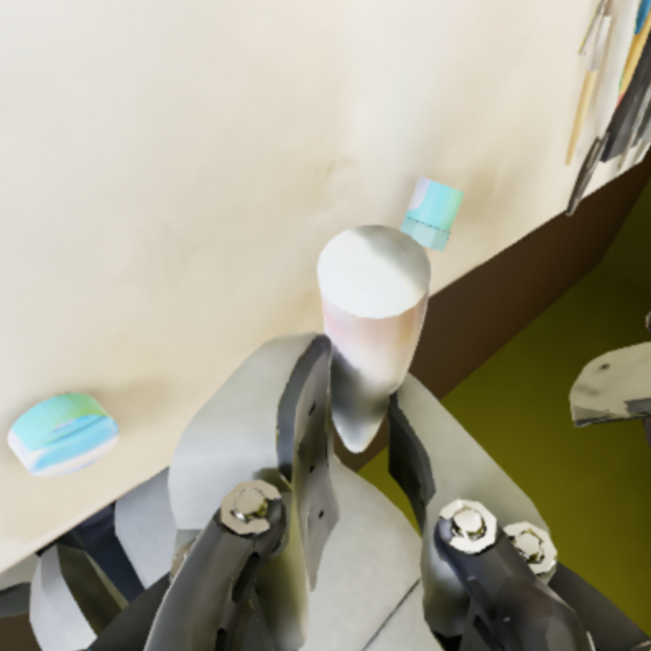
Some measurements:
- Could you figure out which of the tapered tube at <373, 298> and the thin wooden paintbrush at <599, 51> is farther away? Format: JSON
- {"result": "thin wooden paintbrush"}
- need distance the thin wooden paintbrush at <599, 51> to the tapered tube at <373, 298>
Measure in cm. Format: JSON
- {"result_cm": 34.6}
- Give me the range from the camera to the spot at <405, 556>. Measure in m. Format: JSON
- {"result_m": 0.366}
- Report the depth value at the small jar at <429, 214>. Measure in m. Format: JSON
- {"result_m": 0.277}
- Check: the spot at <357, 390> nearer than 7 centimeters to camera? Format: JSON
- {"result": false}
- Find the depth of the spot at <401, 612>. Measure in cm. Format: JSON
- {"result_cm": 33.5}
